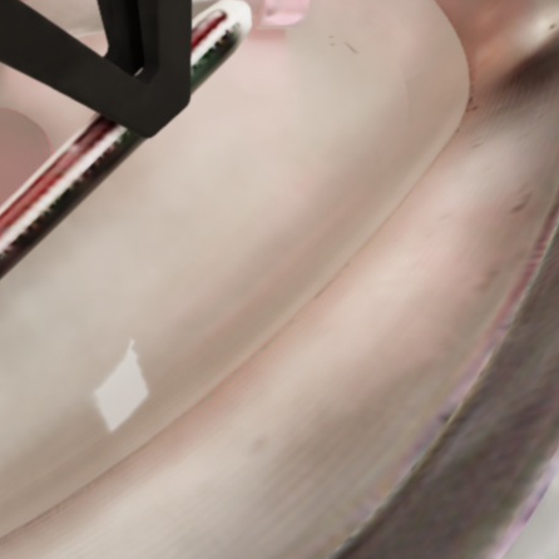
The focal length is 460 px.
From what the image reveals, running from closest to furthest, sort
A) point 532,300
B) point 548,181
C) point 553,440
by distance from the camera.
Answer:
point 553,440 → point 532,300 → point 548,181

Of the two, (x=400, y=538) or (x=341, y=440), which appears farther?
(x=341, y=440)

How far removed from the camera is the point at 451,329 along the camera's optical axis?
6.7 cm

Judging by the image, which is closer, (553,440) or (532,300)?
(553,440)

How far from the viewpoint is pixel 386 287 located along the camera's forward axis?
9.7 cm

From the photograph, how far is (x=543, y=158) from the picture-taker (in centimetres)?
8.5

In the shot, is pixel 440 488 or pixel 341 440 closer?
pixel 440 488

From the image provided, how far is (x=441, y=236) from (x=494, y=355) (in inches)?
1.89

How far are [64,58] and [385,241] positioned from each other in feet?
0.299

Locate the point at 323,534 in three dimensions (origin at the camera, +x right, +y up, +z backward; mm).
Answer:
(7, -29, -48)

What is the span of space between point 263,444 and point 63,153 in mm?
74

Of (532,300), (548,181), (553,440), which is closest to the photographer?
(553,440)

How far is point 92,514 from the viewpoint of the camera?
8.2 cm

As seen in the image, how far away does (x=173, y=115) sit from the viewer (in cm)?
9.8

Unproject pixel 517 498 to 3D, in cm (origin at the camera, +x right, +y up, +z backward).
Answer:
(1.9, -1.7, -3.1)

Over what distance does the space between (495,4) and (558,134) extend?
115mm

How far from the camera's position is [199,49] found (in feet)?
0.316

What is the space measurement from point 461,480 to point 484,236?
0.054 meters

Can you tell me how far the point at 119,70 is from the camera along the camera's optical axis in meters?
0.076

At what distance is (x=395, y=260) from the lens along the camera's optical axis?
107mm

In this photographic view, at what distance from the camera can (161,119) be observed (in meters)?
0.095

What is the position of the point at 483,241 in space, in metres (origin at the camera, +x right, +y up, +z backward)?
(0.039, 0.005, -0.081)

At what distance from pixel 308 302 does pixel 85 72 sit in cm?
8.1
